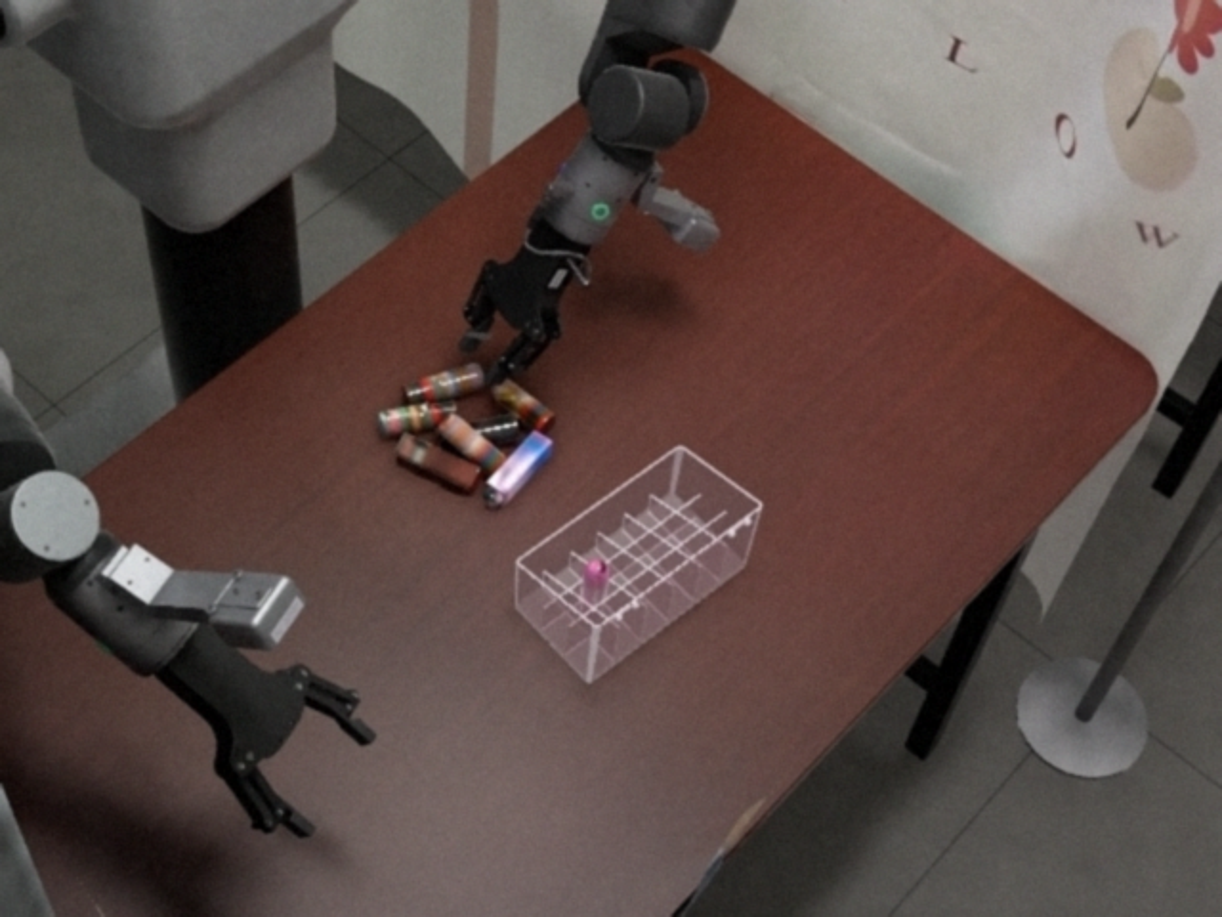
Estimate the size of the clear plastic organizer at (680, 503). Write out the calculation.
Physical span ≈ 19.5 cm
Opposite edges: (539, 632), (735, 485)
Span in pixels = √((735 - 539)² + (632 - 485)²) = 245 px
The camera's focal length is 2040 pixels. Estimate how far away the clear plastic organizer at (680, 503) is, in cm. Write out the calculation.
Depth = focal length · physical span / span in pixels = 2040 · 19.5 / 245 = 162.4 cm
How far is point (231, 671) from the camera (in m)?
1.347
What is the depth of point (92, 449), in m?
2.271
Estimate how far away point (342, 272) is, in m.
2.757
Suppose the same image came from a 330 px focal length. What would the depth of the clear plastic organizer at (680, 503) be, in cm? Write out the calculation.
Depth = focal length · physical span / span in pixels = 330 · 19.5 / 245 = 26.3 cm
